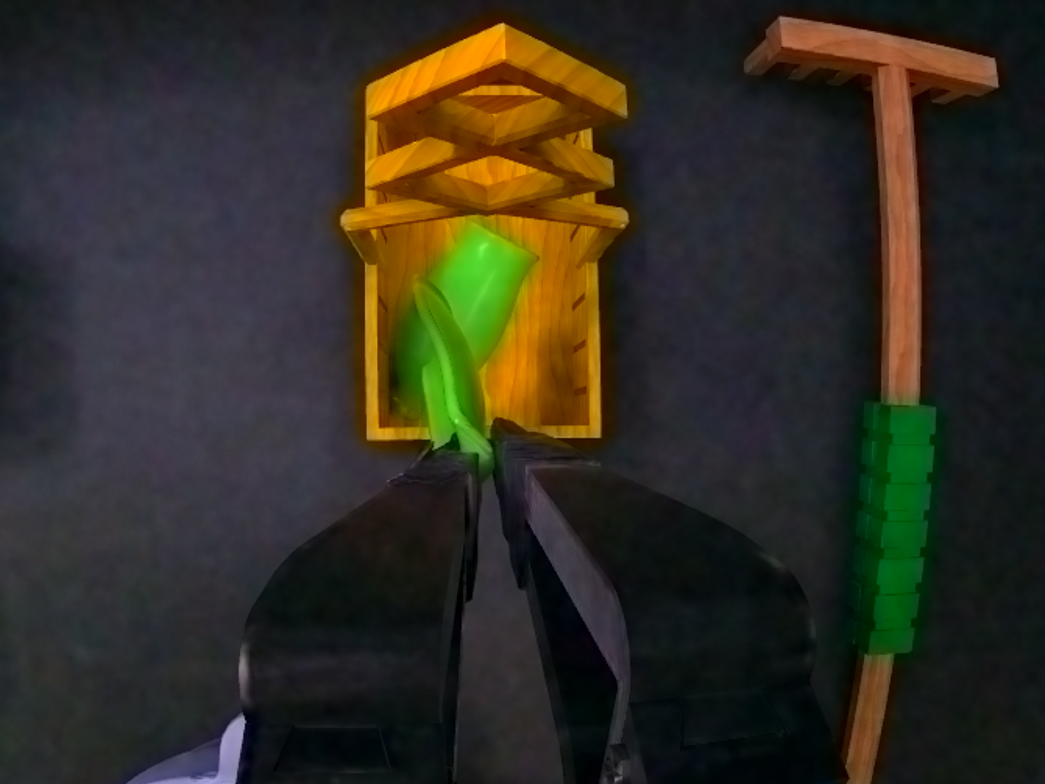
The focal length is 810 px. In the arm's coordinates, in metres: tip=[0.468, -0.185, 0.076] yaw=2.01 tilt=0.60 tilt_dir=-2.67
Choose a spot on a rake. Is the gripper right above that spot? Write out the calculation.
Rake: pixel (891, 541)
Where the gripper would land: (480, 436)
Offset right in the picture ≈ 0.118 m
Offset up in the picture ≈ -0.033 m
Picture right, in the arm's axes = (cos(yaw), sin(yaw)) = (cos(2.01), sin(2.01)) = (-0.425, 0.905)
Picture up, in the arm's axes = (-sin(yaw), cos(yaw)) = (-0.905, -0.425)
Move = offset right × picture right + offset up × picture up = 0.118 × (-0.425, 0.905) + (-0.033) × (-0.905, -0.425) = (-0.020, 0.121) m
New position = tip + move = (0.468, -0.185) + (-0.020, 0.121) = (0.448, -0.064) m
Length of the move = √((-0.020)² + 0.121²) = 0.123 m
Lined up (within 0.02 m)? 0.123 ≥ 0.02, so no
